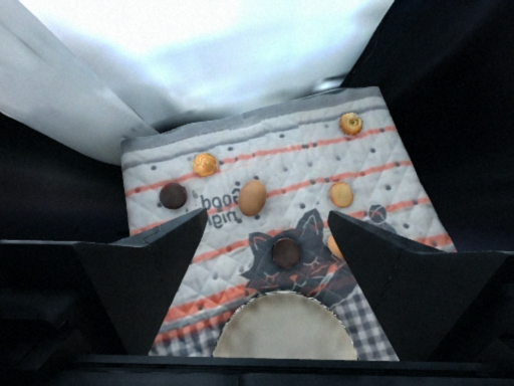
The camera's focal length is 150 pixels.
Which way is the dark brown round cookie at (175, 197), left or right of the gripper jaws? Left.
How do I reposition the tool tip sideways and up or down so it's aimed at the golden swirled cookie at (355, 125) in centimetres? 16.7 cm to the right, 6.8 cm up.
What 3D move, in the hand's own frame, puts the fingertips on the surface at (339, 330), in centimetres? 10.8 cm to the right, 20.2 cm down, 3.4 cm forward.
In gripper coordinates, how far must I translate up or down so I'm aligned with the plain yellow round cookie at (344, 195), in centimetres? 4.1 cm down.
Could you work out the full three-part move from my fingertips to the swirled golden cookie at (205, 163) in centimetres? 9.7 cm to the left, 0.7 cm up, 16.5 cm forward.
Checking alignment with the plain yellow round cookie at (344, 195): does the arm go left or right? Right.
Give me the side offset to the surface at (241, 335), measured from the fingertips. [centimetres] 3.1 cm to the left.
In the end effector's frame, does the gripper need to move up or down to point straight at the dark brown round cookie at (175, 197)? Down.
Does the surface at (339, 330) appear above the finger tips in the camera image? No.
